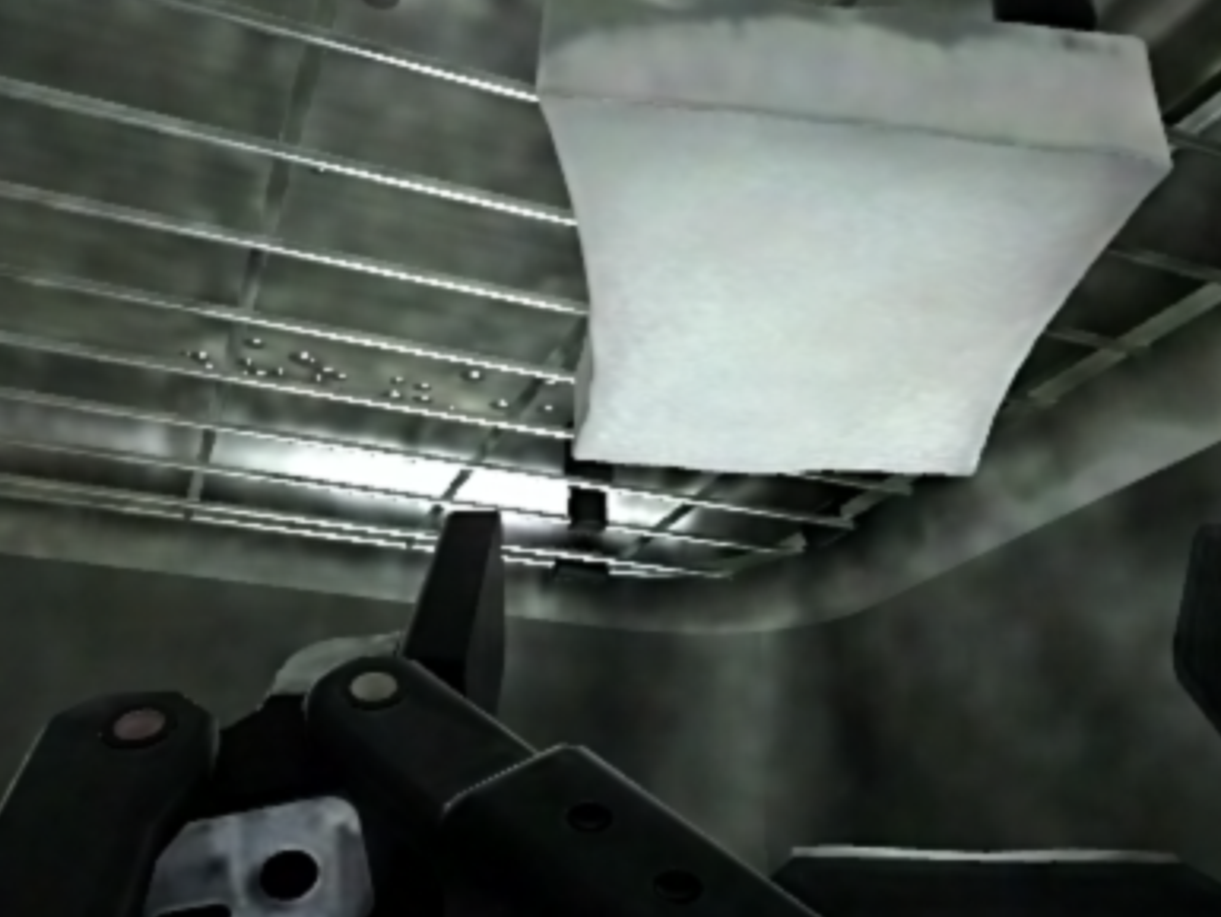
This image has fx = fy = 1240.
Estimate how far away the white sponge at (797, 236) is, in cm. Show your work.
True size ≈ 6.9 cm
Edge pixels: (574, 216), (1090, 263)
Apparent size = sqrt((1090 - 574)^2 + (263 - 216)^2) = 518 px
Depth = focal length * true size / apparent size = 1240 * 6.9 / 518 = 16.5 cm
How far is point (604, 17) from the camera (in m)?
0.14
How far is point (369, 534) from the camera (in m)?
0.35
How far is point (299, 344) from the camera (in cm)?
30.2
